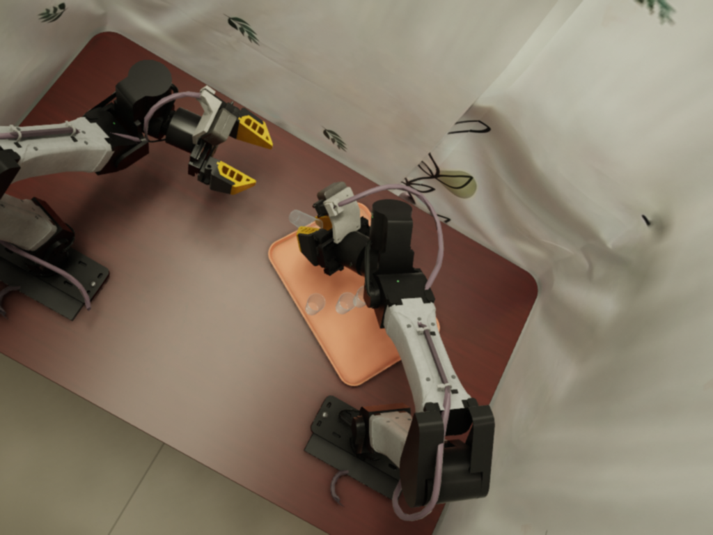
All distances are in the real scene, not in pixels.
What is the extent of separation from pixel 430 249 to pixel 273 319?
328mm

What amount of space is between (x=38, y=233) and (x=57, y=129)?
0.643 ft

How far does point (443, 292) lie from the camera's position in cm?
129.0

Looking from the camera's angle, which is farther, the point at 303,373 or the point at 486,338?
the point at 486,338

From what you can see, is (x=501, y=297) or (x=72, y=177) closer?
(x=72, y=177)

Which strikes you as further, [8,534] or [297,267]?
[8,534]

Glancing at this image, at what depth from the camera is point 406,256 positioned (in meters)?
0.960

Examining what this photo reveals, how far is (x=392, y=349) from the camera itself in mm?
1236

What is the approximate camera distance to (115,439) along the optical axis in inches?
70.32

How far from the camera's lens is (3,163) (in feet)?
2.481

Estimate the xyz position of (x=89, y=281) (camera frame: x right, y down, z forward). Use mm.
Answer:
(-444, 24, 1141)

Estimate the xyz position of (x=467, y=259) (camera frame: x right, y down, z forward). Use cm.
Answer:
(21.3, -1.5, 131.9)

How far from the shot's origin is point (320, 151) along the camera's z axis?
1.316 m

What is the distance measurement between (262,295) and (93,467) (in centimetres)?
87.4

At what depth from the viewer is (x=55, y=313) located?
113.5 centimetres

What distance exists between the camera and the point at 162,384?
1.140 m

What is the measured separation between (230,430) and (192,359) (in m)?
0.137

